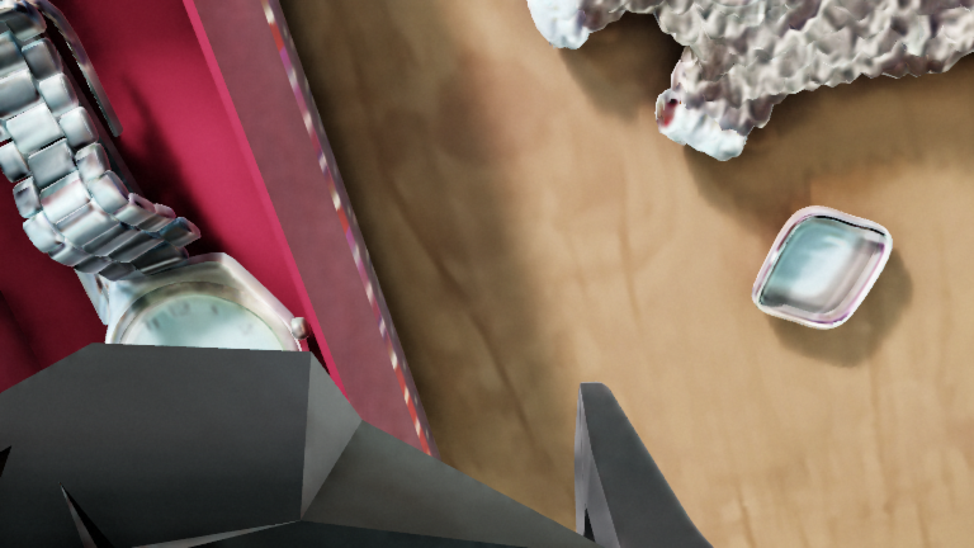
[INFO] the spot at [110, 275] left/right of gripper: Left.
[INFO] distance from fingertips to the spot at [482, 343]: 0.06m.
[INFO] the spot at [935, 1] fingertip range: 0.09m.
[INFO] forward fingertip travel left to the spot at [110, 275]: 0.04m.
